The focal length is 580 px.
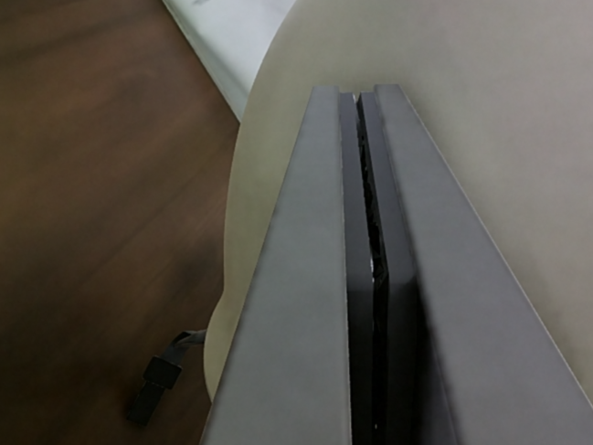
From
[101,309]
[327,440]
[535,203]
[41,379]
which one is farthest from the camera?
[101,309]

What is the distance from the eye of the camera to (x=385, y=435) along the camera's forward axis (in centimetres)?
5.0

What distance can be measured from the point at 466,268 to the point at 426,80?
0.062 metres

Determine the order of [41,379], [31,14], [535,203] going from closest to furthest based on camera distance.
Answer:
[535,203], [41,379], [31,14]

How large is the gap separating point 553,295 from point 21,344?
1.072ft

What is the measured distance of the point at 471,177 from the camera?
0.089m

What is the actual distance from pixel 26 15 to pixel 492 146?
44.0 centimetres

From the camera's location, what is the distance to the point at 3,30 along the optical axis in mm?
411

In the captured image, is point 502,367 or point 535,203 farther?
point 535,203

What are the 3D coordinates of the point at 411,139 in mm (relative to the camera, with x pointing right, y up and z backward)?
(13, 9, -65)

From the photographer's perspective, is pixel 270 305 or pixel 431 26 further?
pixel 431 26

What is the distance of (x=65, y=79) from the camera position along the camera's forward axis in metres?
0.444

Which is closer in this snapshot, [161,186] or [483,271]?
[483,271]

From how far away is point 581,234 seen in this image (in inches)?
3.20

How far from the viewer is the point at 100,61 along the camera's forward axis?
48.4 cm

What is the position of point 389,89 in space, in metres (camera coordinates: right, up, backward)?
(0.014, 0.019, -0.084)

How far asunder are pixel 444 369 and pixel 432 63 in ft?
0.243

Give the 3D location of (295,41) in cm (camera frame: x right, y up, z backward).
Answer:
(0.0, 4.1, -13.1)

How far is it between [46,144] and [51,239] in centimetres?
7.0

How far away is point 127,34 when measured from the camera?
1.731 feet

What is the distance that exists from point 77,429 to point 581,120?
0.344 m

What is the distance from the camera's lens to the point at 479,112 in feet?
0.295

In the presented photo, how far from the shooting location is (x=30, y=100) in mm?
409
